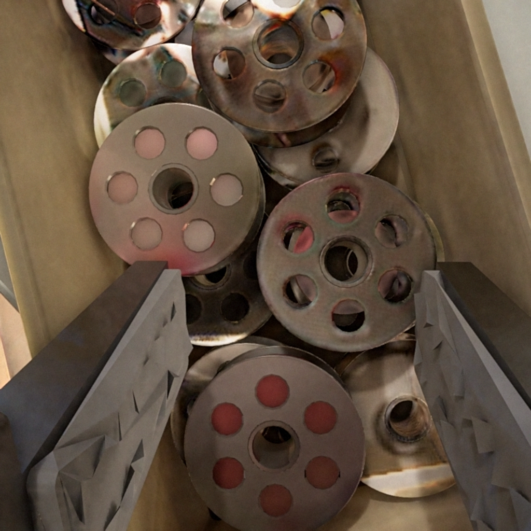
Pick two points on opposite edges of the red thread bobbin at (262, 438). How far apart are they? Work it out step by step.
Actual span ≈ 2.6 cm
Opposite edges: (184, 438), (364, 438)
Span in the image = 364 - 184 = 180 px
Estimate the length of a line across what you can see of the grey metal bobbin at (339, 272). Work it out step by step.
Actual span ≈ 2.6 cm
Opposite edges: (311, 344), (377, 177)
Span in the image = √((377 - 311)² + (344 - 177)²) = 180 px
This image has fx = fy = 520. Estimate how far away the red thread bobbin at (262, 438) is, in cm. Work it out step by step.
Depth = focal length × actual span / span in the image = 520 × 2.6 / 180 = 7.5 cm
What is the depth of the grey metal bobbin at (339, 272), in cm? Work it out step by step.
Depth = focal length × actual span / span in the image = 520 × 2.6 / 180 = 7.5 cm
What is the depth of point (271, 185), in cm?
9.9
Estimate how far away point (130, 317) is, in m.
0.06
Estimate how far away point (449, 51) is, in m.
0.07
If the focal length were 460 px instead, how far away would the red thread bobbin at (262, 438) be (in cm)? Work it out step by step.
Depth = focal length × actual span / span in the image = 460 × 2.6 / 180 = 6.6 cm
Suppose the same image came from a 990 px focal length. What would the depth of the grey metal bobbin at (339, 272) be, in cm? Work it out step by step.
Depth = focal length × actual span / span in the image = 990 × 2.6 / 180 = 14.3 cm
